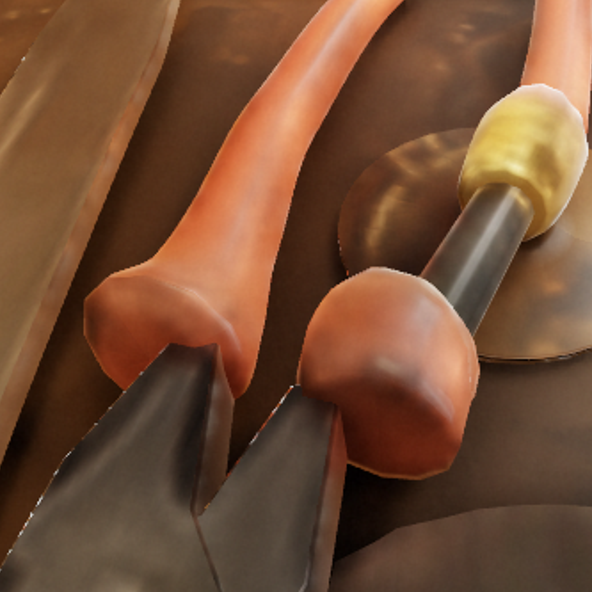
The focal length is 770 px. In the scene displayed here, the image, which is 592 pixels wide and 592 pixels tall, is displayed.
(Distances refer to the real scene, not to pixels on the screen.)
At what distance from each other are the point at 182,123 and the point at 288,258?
4.4 cm

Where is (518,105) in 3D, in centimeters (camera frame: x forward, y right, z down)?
(11.1, 3.4, -2.9)

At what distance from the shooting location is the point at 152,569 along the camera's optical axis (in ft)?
0.255

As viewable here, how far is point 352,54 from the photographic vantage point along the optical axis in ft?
0.483

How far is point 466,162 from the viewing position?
110mm

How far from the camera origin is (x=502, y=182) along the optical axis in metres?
0.106

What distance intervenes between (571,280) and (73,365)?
72mm

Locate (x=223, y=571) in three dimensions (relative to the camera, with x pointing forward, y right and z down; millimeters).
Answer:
(77, -6, 25)

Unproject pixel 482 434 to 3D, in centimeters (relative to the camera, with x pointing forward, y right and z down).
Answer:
(10.0, 2.4, 1.8)

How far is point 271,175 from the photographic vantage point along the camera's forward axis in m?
0.117

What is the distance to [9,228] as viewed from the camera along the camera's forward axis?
0.122 metres

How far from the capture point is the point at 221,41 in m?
0.173

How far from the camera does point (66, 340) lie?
11.9cm

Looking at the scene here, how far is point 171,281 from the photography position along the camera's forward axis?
95 mm
